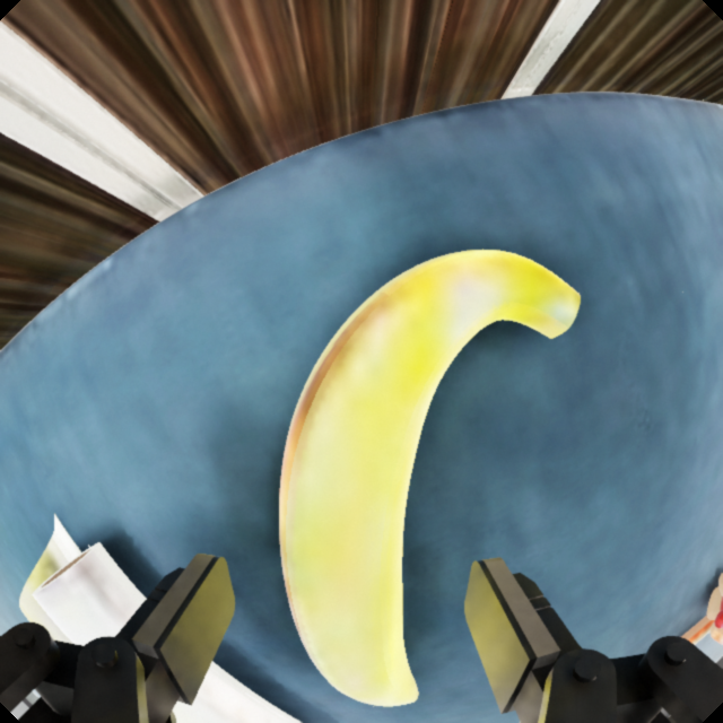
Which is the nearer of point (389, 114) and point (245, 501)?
point (245, 501)

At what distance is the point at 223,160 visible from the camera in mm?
315

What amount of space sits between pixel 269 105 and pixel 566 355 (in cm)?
34.2

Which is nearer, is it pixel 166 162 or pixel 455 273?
pixel 455 273

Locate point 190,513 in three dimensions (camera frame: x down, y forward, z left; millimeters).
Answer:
(54, 103, 61)

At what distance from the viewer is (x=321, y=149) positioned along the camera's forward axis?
0.095 metres

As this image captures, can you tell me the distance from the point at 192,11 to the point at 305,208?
213mm

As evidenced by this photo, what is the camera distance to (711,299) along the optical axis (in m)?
0.098

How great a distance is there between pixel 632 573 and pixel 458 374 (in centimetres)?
14.5

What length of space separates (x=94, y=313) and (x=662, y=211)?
23.1 centimetres

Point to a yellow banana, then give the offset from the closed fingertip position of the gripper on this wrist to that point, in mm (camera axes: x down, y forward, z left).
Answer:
[386,336], offset (-66, -5, -9)

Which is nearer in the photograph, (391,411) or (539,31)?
(391,411)

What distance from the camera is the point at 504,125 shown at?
0.309 ft

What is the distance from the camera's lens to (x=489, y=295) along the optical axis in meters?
0.073

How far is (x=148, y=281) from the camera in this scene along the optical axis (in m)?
0.097

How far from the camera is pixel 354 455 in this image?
0.069 metres

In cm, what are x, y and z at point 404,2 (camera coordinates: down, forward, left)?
(-32.4, 18.5, -3.9)

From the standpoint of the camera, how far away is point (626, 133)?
0.306 ft
